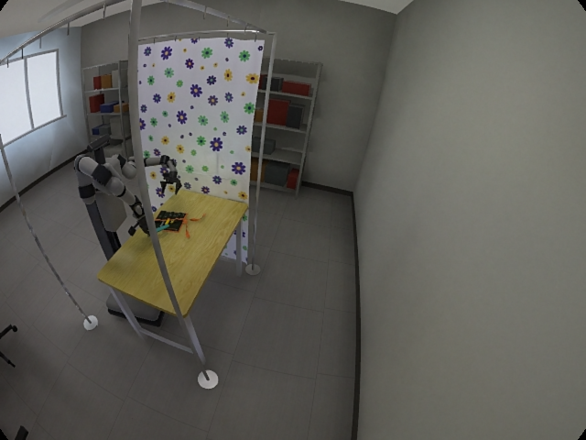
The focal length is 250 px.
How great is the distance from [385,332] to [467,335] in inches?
29.58

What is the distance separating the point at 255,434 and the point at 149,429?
2.218ft

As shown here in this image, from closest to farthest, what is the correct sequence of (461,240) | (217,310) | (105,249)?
(461,240) → (105,249) → (217,310)

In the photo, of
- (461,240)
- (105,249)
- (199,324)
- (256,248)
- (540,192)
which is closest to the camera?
(540,192)

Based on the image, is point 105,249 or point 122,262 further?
point 105,249

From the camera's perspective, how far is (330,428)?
118.1cm

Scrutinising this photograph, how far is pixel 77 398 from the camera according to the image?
0.910m

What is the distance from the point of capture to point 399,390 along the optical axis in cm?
90.0

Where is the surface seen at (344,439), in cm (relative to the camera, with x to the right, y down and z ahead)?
(32.9, 139.6, 111.7)

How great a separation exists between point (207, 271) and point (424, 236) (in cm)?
112.8

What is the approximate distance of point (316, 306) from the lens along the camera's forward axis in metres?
2.003

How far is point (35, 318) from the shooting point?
1.201m

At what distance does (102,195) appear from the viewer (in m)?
1.056

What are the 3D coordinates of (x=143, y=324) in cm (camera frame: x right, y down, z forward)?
(-115.9, 81.2, 155.8)

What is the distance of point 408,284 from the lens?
1187mm

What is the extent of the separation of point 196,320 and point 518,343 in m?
1.927

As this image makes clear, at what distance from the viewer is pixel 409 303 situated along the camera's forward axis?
1114mm

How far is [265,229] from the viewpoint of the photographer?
2.743 meters

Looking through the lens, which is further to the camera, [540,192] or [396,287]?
[396,287]

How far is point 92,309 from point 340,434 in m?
2.118

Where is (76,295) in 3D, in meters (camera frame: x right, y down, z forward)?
(-1.943, 0.678, 1.550)

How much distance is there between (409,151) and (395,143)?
41.1 cm

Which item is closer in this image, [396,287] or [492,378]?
[492,378]
